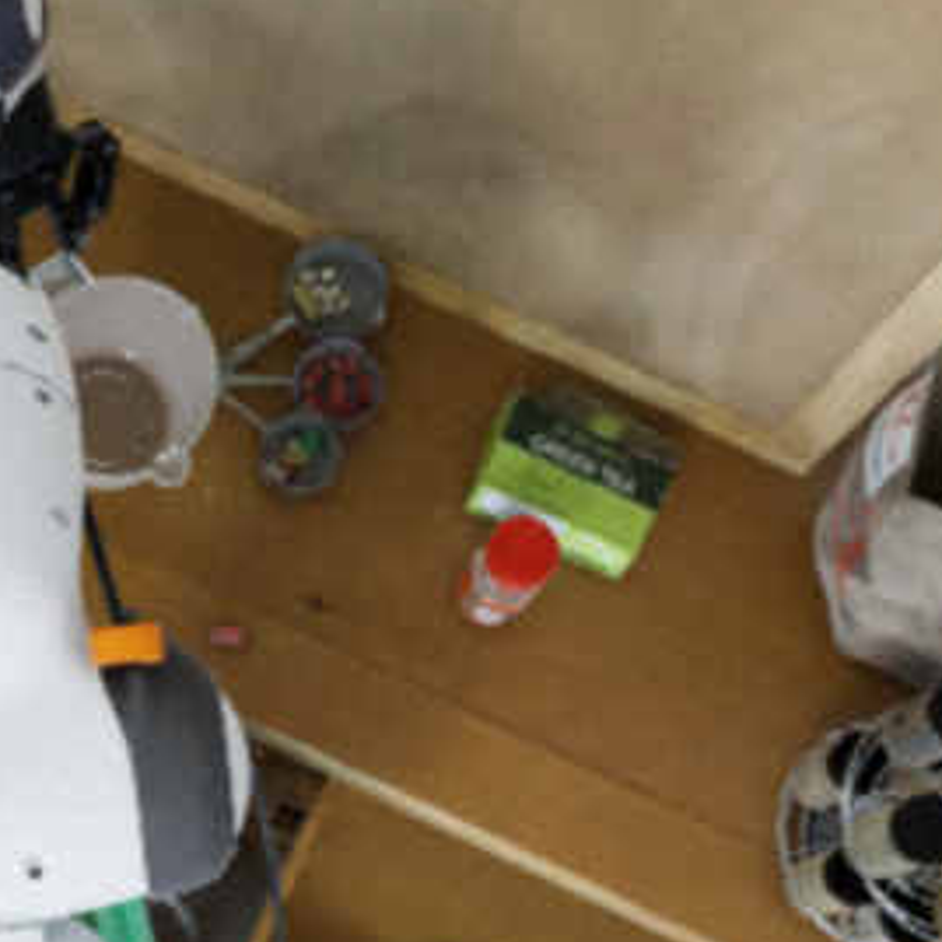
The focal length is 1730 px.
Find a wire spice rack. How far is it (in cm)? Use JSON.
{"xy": [814, 842], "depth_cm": 133.2}
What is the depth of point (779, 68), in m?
1.040
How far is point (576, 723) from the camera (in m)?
1.349
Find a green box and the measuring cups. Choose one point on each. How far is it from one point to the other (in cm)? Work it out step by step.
Green box: pixel (562, 471), depth: about 133.9 cm
Measuring cups: pixel (358, 316), depth: about 142.6 cm
Gap in the image plane: about 20.1 cm
Depth gap = 142.6 - 133.9 = 8.7 cm
Distance = sqrt(gap in the image plane^2 + depth gap^2) = sqrt(20.1^2 + 8.7^2) = 21.9 cm
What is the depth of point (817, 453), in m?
1.388
